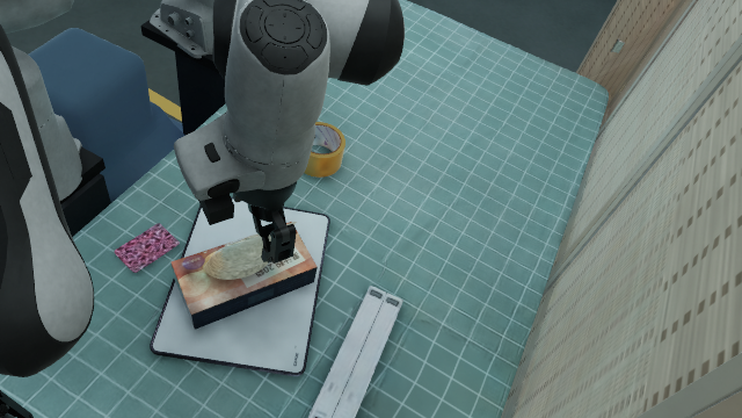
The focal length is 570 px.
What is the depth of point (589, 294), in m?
0.798
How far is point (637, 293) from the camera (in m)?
0.624
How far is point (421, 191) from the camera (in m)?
1.102
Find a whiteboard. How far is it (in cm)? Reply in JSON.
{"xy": [259, 346], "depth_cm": 84.2}
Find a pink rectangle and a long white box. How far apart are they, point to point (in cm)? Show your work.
Pink rectangle: at (153, 240), depth ≈ 92.5 cm
Long white box: at (370, 314), depth ≈ 89.7 cm
Difference across the image ≈ 37.0 cm
Depth difference = 92.5 − 89.7 = 2.8 cm
Distance = √(difference across the image² + depth difference²) = √(37.0² + 2.8²) = 37.1 cm
